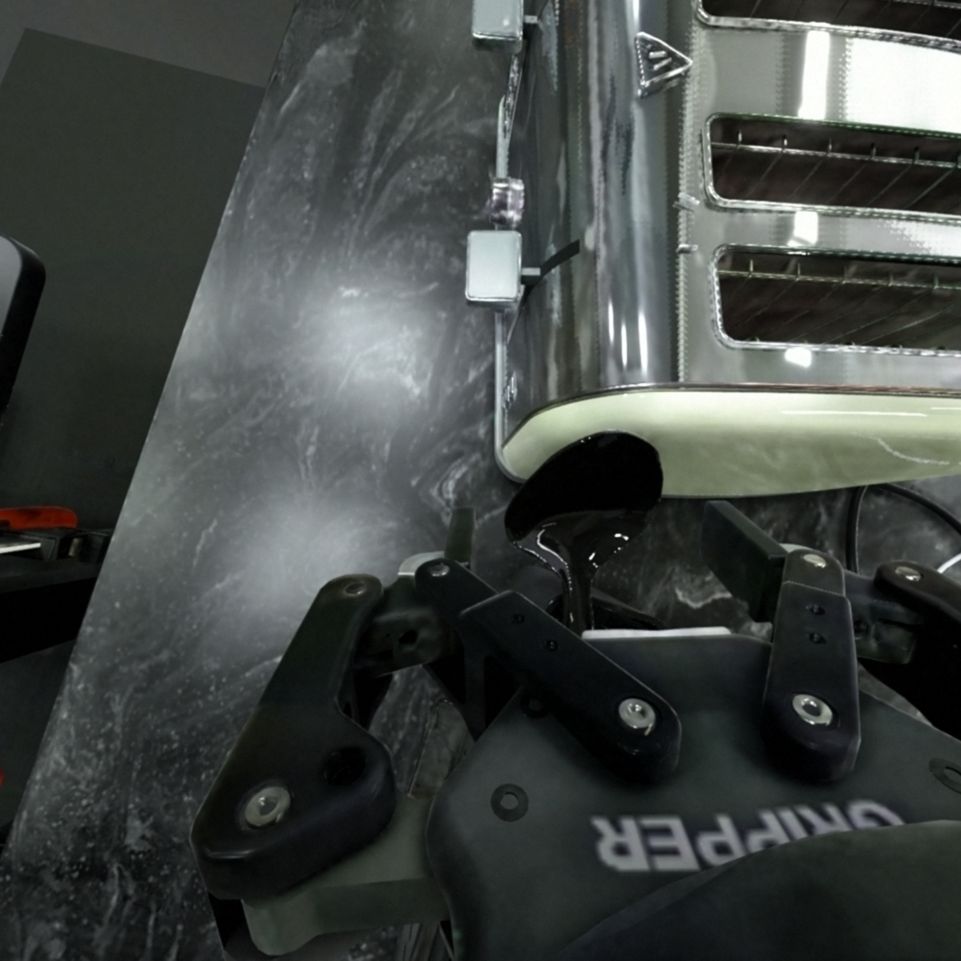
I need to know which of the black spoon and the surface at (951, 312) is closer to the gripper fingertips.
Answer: The black spoon
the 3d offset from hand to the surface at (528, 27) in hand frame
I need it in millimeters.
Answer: 14 millimeters left, then 193 millimeters up, then 102 millimeters forward
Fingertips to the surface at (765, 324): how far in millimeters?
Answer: 130 millimeters
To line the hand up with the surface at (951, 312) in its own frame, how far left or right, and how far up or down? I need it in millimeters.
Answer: 164 millimeters right, then 70 millimeters up
